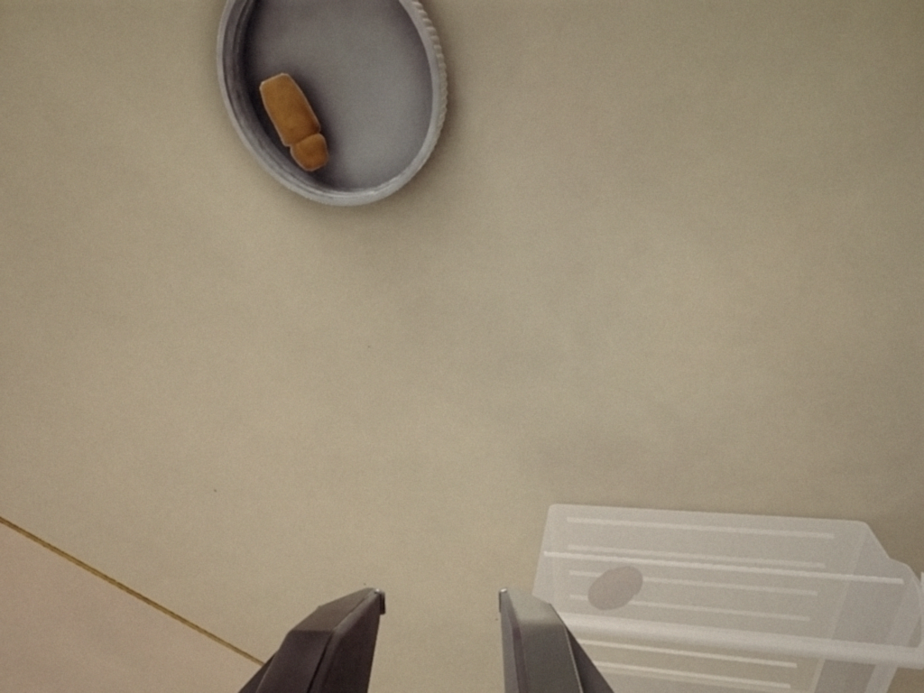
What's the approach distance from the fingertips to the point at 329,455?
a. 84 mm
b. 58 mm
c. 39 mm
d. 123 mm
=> a
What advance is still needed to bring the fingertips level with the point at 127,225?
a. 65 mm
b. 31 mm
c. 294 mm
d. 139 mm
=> a
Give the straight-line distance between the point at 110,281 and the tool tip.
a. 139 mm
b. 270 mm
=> a
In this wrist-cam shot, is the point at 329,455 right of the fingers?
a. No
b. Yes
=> a
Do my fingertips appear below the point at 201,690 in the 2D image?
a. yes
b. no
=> b
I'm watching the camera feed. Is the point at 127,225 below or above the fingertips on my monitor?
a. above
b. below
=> a
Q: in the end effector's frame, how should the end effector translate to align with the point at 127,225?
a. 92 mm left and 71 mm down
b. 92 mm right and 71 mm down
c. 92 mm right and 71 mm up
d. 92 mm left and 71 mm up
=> d
